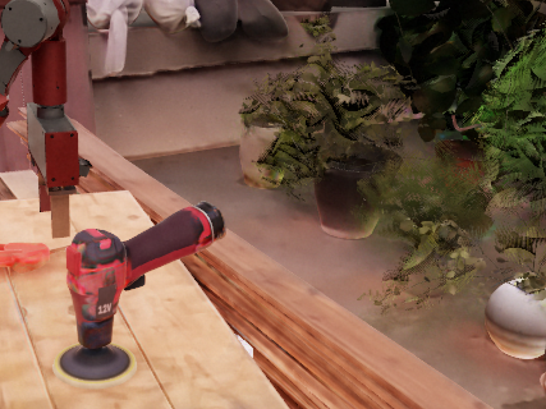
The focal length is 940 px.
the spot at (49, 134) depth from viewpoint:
119 centimeters
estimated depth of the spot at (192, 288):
129 centimeters
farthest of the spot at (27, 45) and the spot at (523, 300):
the spot at (523, 300)
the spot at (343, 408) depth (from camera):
125 centimeters
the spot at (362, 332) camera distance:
131 centimeters
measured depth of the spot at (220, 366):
111 centimeters
